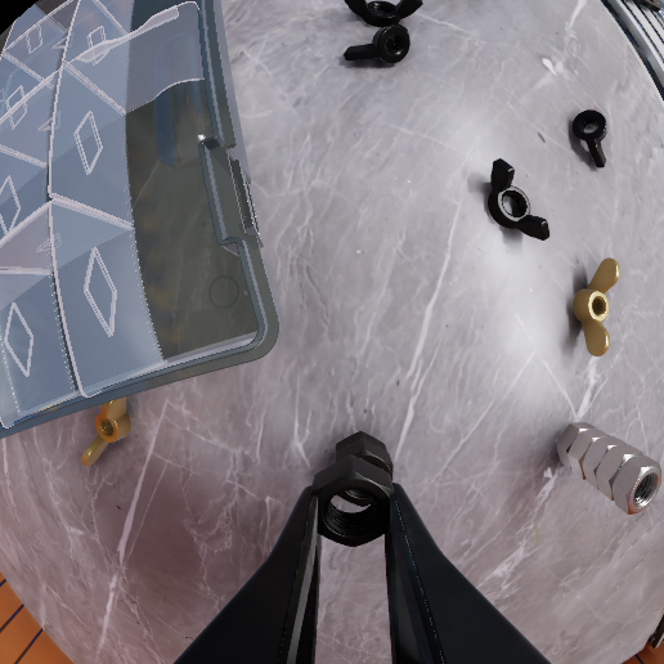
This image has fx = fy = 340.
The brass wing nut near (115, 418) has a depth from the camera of 14.0 centimetres.
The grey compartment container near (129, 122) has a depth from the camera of 14.1 centimetres.
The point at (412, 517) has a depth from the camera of 7.2 centimetres.
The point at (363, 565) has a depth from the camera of 15.4 centimetres.
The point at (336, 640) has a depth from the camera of 15.8 centimetres.
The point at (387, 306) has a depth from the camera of 14.6 centimetres.
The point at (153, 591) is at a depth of 15.9 centimetres.
